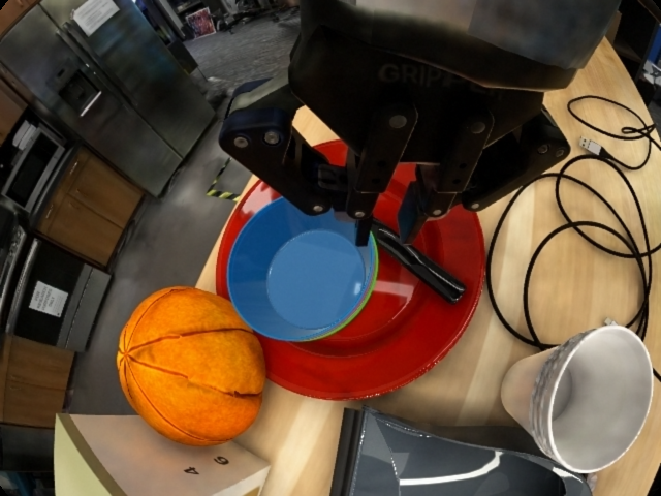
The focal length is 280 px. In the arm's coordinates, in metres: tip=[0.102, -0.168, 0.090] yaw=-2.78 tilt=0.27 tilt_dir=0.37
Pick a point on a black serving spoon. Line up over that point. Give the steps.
Black serving spoon: pixel (396, 250)
Where the gripper would land: (391, 272)
Gap right in the image ≈ 0.006 m
Gap up in the image ≈ 0.011 m
Image right, in the arm's axes = (cos(yaw), sin(yaw)) = (cos(-2.78), sin(-2.78)) = (-0.935, -0.354)
Image up, in the arm's axes = (-sin(yaw), cos(yaw)) = (0.354, -0.935)
Move = gap right · image right + gap up · image up = 0.006 · (-0.935, -0.354) + 0.011 · (0.354, -0.935) = (-0.002, -0.012) m
Goal = tip + move = (0.102, -0.168) + (-0.002, -0.012) = (0.100, -0.180) m
Length of the move = √((-0.002)² + (-0.012)²) = 0.012 m
Already lined up (within 0.02 m)? 0.012 < 0.02, so yes
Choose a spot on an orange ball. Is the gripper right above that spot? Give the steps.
Orange ball: pixel (178, 380)
Where the gripper would land: (391, 272)
Gap right in the image ≈ -0.137 m
Gap up in the image ≈ -0.093 m
Image right, in the arm's axes = (cos(yaw), sin(yaw)) = (cos(-2.78), sin(-2.78)) = (-0.935, -0.354)
Image up, in the arm's axes = (-sin(yaw), cos(yaw)) = (0.354, -0.935)
Move = gap right · image right + gap up · image up = -0.137 · (-0.935, -0.354) + (-0.093) · (0.354, -0.935) = (0.095, 0.135) m
Goal = tip + move = (0.102, -0.168) + (0.095, 0.135) = (0.197, -0.033) m
Length of the move = √(0.095² + 0.135²) = 0.165 m
Lined up (within 0.02 m)? 0.165 ≥ 0.02, so no
